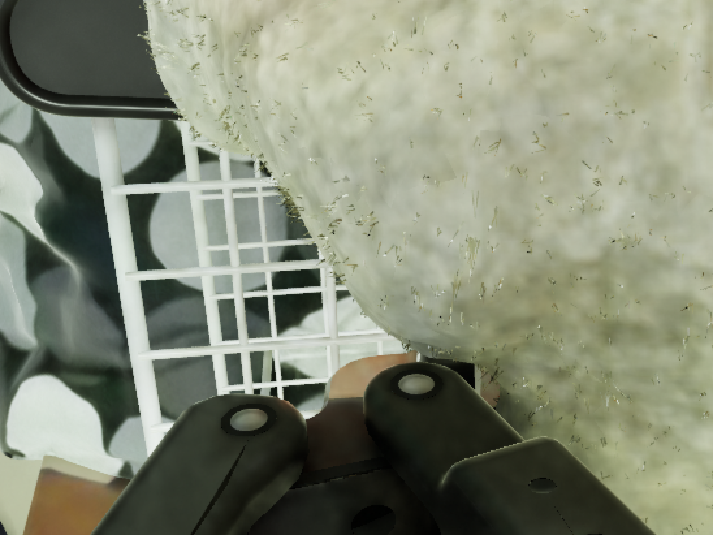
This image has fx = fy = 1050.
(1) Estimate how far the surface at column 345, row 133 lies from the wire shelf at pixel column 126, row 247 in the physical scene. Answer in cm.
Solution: The vector from the wire shelf at pixel column 126, row 247 to the surface at column 345, row 133 has a length of 20.7 centimetres.
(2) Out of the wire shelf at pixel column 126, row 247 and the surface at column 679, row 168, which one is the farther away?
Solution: Between the wire shelf at pixel column 126, row 247 and the surface at column 679, row 168, the object deeper in the scene is the wire shelf at pixel column 126, row 247.
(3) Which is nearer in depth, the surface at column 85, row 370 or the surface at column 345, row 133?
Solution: Of the surface at column 85, row 370 and the surface at column 345, row 133, the camera is closer to the surface at column 345, row 133.
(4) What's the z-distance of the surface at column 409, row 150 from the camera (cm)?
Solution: Relative to the camera, the surface at column 409, row 150 sits at a depth of 10.5 centimetres.
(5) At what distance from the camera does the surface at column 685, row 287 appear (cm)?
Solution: The surface at column 685, row 287 is at a depth of 10.4 centimetres.
